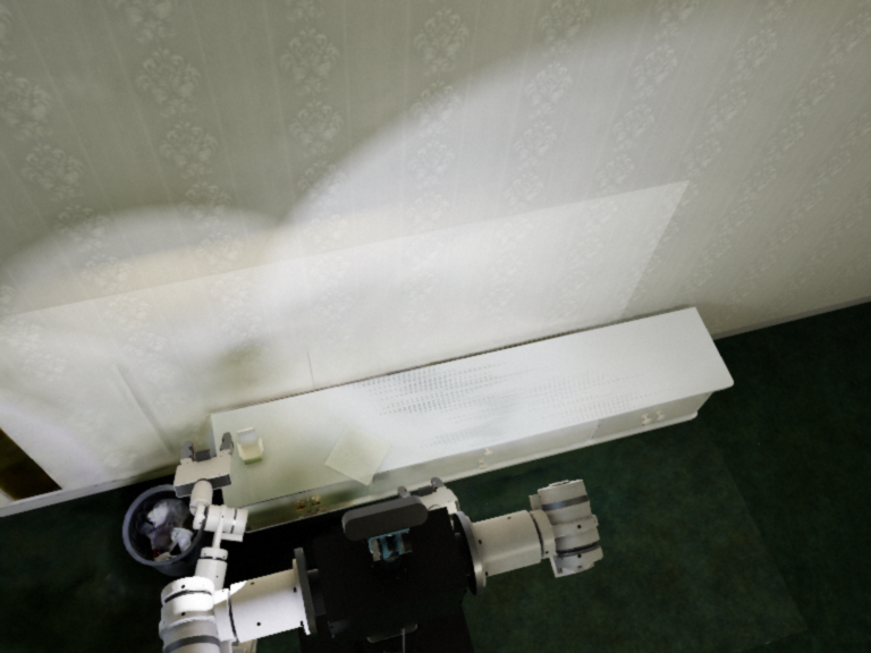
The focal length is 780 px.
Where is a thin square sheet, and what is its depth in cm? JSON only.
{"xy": [366, 454], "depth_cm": 255.4}
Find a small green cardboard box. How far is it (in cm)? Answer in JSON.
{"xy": [247, 440], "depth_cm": 250.2}
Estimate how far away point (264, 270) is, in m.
2.03
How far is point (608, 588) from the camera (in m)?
2.81
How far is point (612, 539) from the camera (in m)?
2.90
